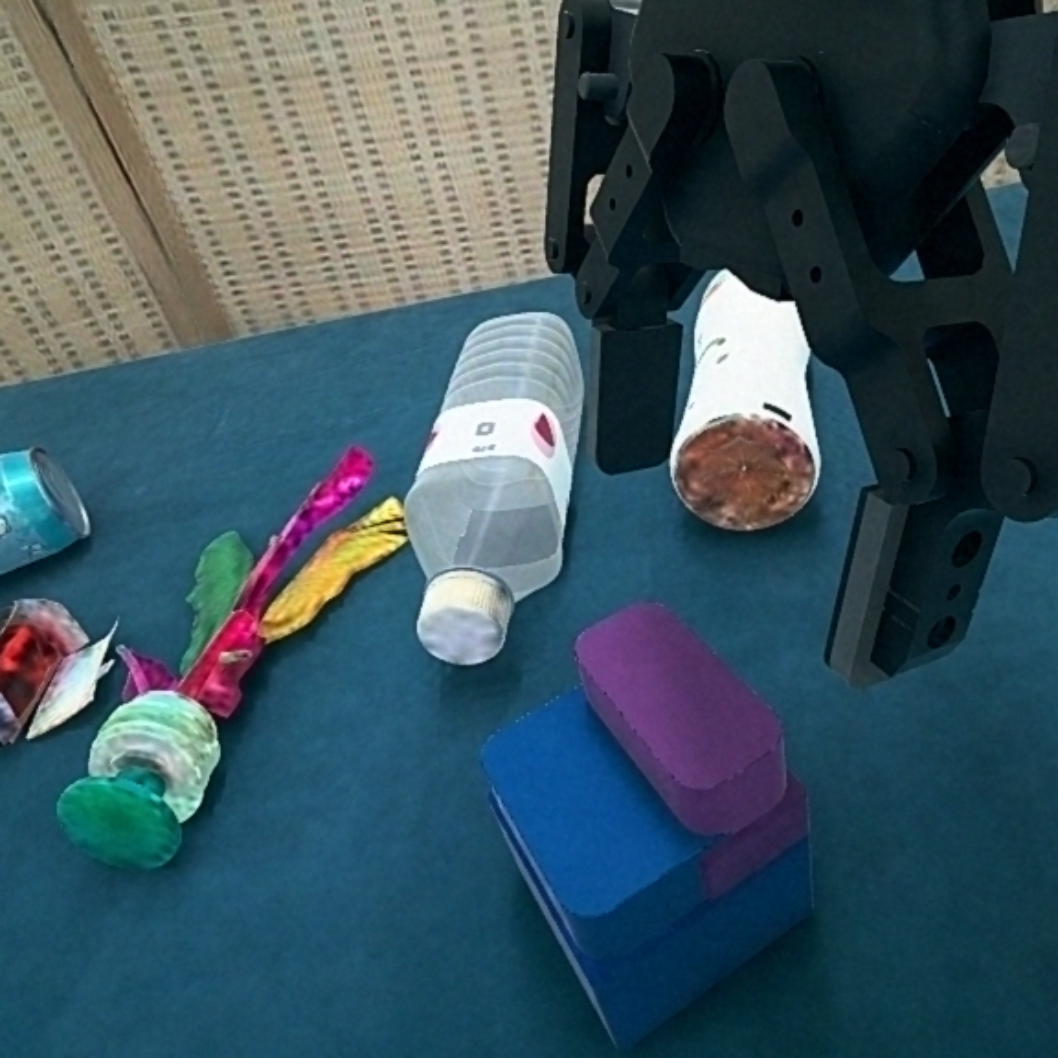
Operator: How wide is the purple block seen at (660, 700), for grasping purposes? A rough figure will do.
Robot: ~3 cm
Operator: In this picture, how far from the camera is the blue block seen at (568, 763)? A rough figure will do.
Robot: ~21 cm
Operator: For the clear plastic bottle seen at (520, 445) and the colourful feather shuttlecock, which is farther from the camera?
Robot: the clear plastic bottle
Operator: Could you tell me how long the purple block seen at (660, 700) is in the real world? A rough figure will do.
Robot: ~7 cm
